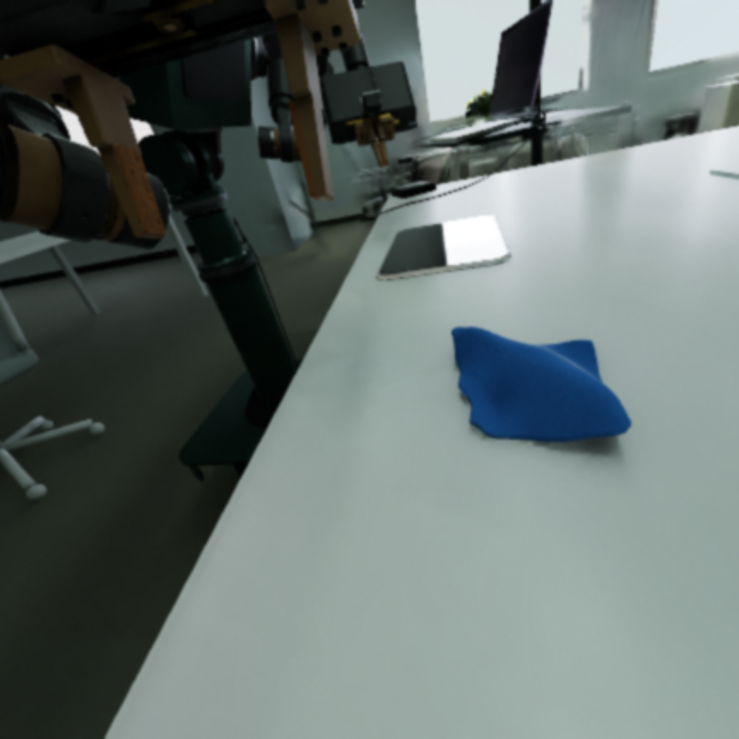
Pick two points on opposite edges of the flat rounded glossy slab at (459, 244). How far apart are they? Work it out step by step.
Real size ≈ 16.4 cm
Endpoints: (385, 255), (504, 238)
Size in the image = sqrt((504 - 385)^2 + (255 - 238)^2) = 120 px
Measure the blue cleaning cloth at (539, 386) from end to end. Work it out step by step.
Real size ≈ 9.2 cm
Endpoints: (458, 381), (612, 391)
Size in the image = sqrt((612 - 458)^2 + (391 - 381)^2) = 154 px
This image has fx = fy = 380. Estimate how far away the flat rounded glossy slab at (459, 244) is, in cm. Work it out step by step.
Depth = focal length * real size / size in the image = 380 * 16.4 / 120 = 51.9 cm
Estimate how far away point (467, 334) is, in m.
0.269
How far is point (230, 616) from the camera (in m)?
0.157
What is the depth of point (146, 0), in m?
0.116
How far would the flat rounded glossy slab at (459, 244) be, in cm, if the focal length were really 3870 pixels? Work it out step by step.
Depth = focal length * real size / size in the image = 3870 * 16.4 / 120 = 528.9 cm
